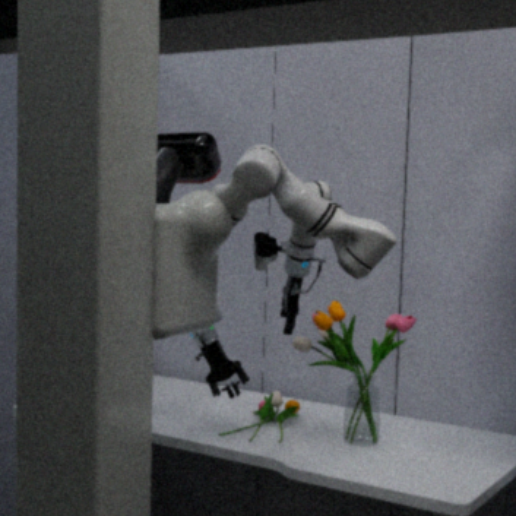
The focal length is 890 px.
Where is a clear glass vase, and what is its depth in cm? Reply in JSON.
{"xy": [367, 415], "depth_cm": 203.6}
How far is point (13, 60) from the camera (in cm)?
253.1
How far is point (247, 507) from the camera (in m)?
2.650
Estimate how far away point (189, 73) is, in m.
2.712
